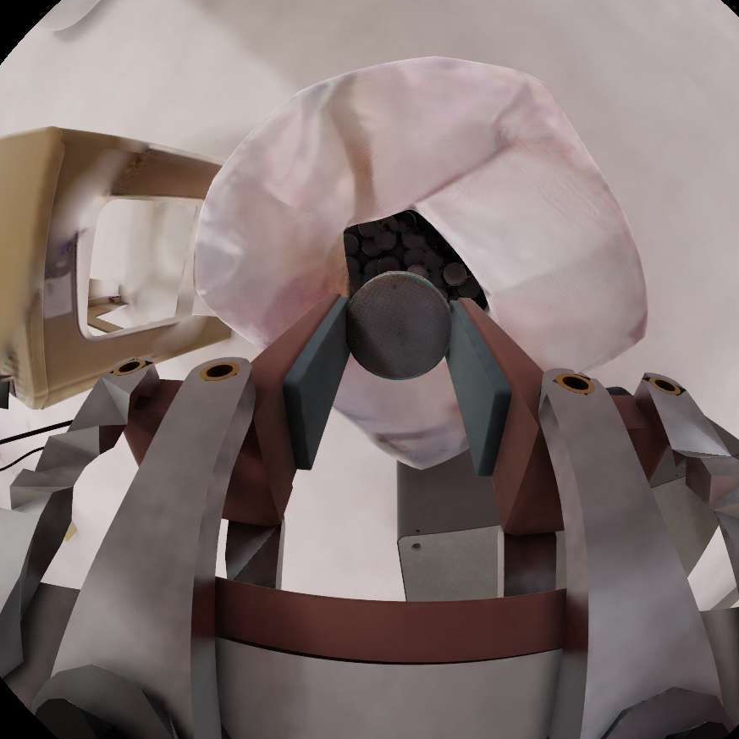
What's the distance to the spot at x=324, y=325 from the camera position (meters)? Somewhere near 0.081 metres.
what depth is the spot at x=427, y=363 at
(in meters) It's 0.104 metres away.
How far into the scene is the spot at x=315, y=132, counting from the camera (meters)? That's 0.186 metres.
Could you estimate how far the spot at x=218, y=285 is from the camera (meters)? 0.238 metres, roughly.
